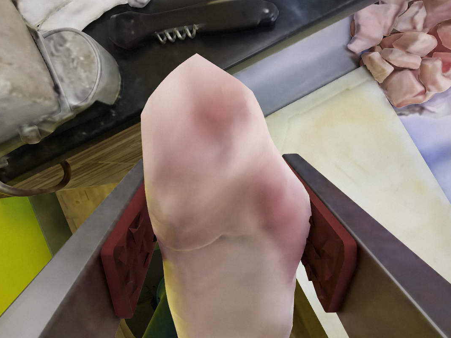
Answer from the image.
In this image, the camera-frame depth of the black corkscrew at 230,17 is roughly 16.6cm.
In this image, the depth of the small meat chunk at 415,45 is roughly 29.8cm.
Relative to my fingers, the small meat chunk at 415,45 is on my right.
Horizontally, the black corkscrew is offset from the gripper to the right.
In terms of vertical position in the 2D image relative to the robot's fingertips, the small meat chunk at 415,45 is further up.
